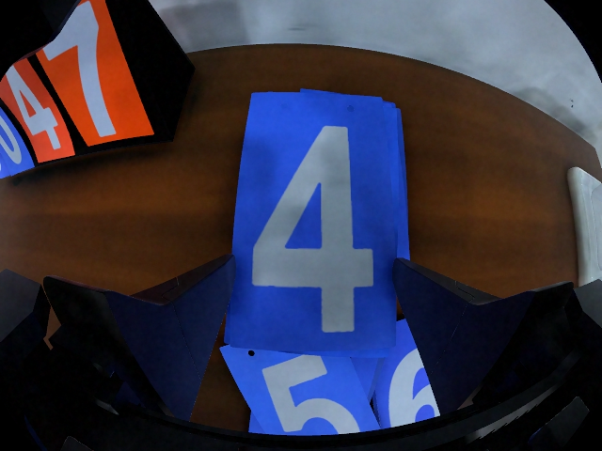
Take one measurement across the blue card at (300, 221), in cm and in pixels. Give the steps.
True span ≈ 7.9 cm
Endpoints: (234, 221), (393, 221)
Span in the image = 393 - 234 = 159 px
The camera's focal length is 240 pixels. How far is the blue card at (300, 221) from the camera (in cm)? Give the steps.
Depth = focal length × true span / span in the image = 240 × 7.9 / 159 = 11.9 cm
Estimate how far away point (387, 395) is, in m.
0.14
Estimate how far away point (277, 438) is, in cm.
3.3
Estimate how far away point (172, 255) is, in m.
0.15
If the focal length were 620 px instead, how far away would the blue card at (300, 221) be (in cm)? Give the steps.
Depth = focal length × true span / span in the image = 620 × 7.9 / 159 = 30.8 cm
